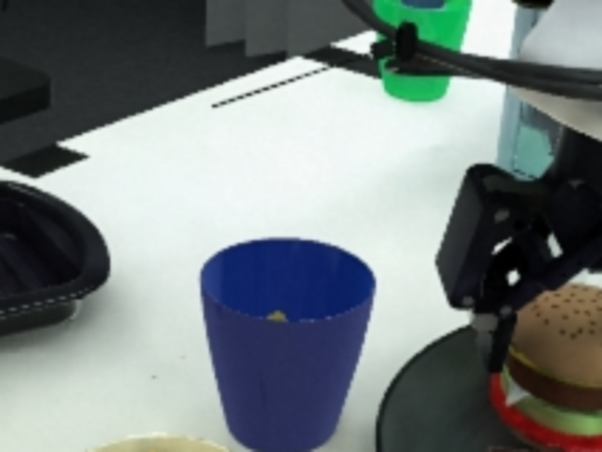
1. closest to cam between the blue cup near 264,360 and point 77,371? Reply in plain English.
Looking at the blue cup near 264,360 and point 77,371, what sits nearer the lens is the blue cup near 264,360.
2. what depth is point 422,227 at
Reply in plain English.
The camera is separated from point 422,227 by 78.7 cm.
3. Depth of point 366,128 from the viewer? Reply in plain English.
From where the picture was taken, point 366,128 is about 93.5 cm away.
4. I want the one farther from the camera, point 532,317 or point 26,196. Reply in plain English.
Of point 532,317 and point 26,196, the one sitting further away is point 26,196.
